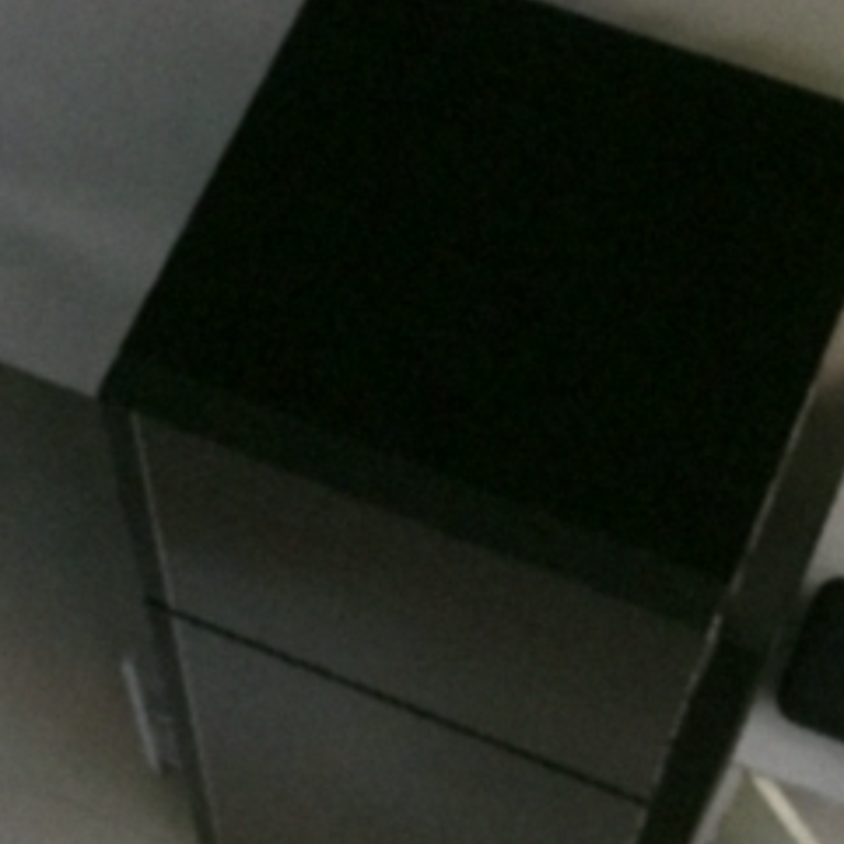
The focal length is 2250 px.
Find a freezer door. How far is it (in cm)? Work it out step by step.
Position in the image: (208, 544)
Edges: (112, 470), (689, 692)
Span in pixels = sqrt((689 - 112)^2 + (692 - 470)^2) = 618 px
Actual span ≈ 65.3 cm
Depth = focal length * actual span / span in pixels = 2250 * 65.3 / 618 = 237.7 cm
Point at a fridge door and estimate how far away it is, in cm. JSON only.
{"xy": [302, 814], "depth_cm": 327.8}
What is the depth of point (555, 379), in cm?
224.9
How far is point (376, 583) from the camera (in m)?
2.385
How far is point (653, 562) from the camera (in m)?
2.167
